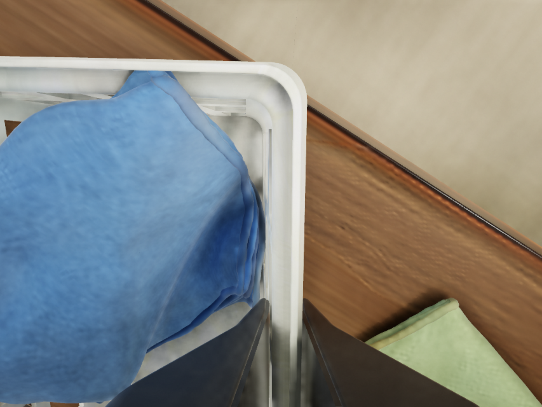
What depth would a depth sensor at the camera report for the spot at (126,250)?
About 127 millimeters from the camera.
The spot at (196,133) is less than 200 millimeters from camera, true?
Yes
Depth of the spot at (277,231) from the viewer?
117 millimeters.
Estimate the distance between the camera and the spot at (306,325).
Roughly 121 millimeters from the viewpoint.
